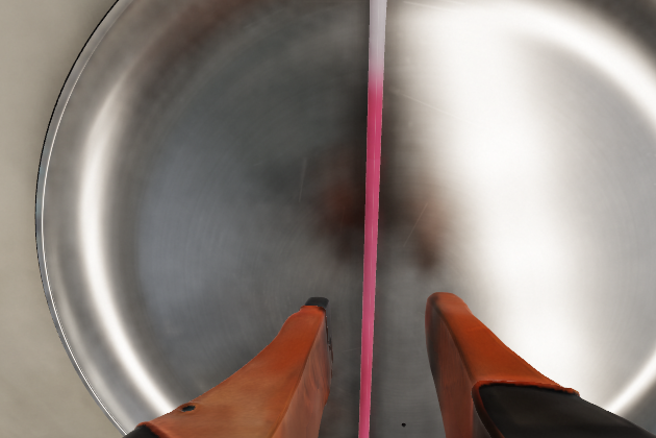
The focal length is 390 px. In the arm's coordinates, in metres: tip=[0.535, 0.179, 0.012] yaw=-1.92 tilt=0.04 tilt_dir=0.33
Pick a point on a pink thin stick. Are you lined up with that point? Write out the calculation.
Pink thin stick: pixel (371, 250)
Spot straight below the gripper: (381, 274)
Offset right in the picture ≈ -0.004 m
Offset up in the picture ≈ 0.013 m
Picture right, in the arm's axes = (cos(yaw), sin(yaw)) = (cos(-1.92), sin(-1.92)) = (-0.342, -0.940)
Picture up, in the arm's axes = (-sin(yaw), cos(yaw)) = (0.940, -0.342)
Move = offset right × picture right + offset up × picture up = -0.004 × (-0.342, -0.940) + 0.013 × (0.940, -0.342) = (0.014, -0.001) m
New position = tip + move = (0.535, 0.179) + (0.014, -0.001) = (0.549, 0.178) m
Length of the move = √(0.014² + (-0.001)²) = 0.014 m
Lined up (within 0.02 m)? 0.014 < 0.02, so yes
